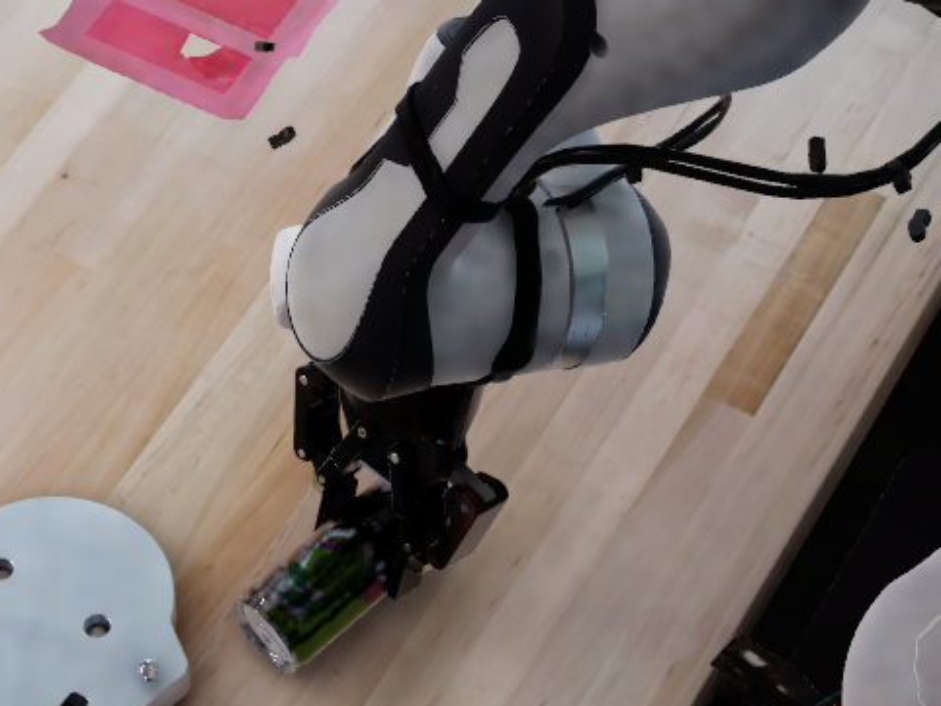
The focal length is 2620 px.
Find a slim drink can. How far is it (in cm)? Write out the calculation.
Pixel: (343, 593)
Endpoints: (301, 542), (362, 614)
Span in pixels = sqrt((362 - 301)^2 + (614 - 542)^2) = 94 px
Actual span: about 5.2 cm
Depth = focal length * actual span / span in pixels = 2620 * 5.2 / 94 = 144.9 cm
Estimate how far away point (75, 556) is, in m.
1.496
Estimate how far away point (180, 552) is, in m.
1.522
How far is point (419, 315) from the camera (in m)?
1.168
